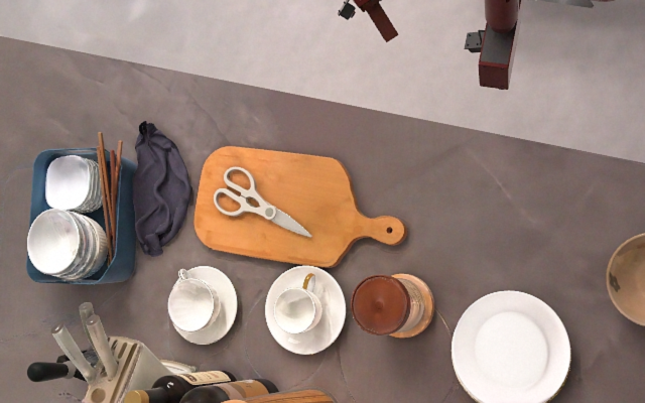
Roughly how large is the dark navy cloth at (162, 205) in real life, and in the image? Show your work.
Physical span ≈ 21.9 cm
Edges: (162, 132), (162, 253)
Span in the image = 253 − 132 = 121 px
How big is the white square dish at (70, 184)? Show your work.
Physical span ≈ 9.7 cm
Edges: (69, 156), (69, 209)
Span in the image = 209 − 156 = 53 px
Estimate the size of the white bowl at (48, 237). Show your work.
Physical span ≈ 11.7 cm
Edges: (55, 208), (55, 275)
Span in the image = 275 − 208 = 67 px
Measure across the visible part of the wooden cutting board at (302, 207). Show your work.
Physical span ≈ 18.4 cm
Edges: (295, 263), (310, 155)
Span in the image = √((310 − 295)² + (263 − 155)²) = 109 px
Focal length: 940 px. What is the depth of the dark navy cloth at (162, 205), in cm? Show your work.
Distance = focal length × physical span ÷ span in the image = 940 × 21.9 ÷ 121 = 170.1 cm
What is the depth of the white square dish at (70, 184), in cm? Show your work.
Distance = focal length × physical span ÷ span in the image = 940 × 9.7 ÷ 53 = 172.0 cm
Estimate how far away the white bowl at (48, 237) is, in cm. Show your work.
Distance = focal length × physical span ÷ span in the image = 940 × 11.7 ÷ 67 = 164.1 cm
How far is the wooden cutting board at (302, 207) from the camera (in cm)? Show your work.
Distance = focal length × physical span ÷ span in the image = 940 × 18.4 ÷ 109 = 158.7 cm
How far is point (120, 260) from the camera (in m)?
1.67
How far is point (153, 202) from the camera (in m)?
1.72
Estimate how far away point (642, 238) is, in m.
1.31
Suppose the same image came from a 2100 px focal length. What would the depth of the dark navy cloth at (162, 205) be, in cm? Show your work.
Distance = focal length × physical span ÷ span in the image = 2100 × 21.9 ÷ 121 = 380.1 cm
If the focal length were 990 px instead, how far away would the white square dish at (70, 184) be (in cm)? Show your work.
Distance = focal length × physical span ÷ span in the image = 990 × 9.7 ÷ 53 = 181.2 cm
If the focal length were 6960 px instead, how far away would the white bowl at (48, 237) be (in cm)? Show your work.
Distance = focal length × physical span ÷ span in the image = 6960 × 11.7 ÷ 67 = 1215.4 cm
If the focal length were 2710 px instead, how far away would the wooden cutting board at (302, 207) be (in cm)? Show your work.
Distance = focal length × physical span ÷ span in the image = 2710 × 18.4 ÷ 109 = 457.5 cm
